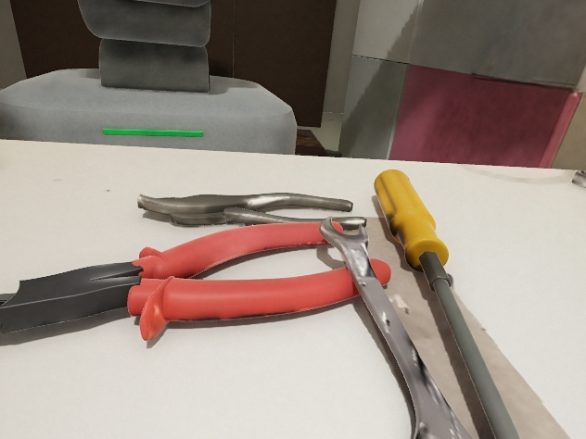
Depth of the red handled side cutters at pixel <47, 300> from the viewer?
11.0 cm
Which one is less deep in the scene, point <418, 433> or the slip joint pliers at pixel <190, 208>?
point <418, 433>
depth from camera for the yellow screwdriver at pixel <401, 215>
18.5 cm
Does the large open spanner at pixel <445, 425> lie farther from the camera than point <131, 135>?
nope
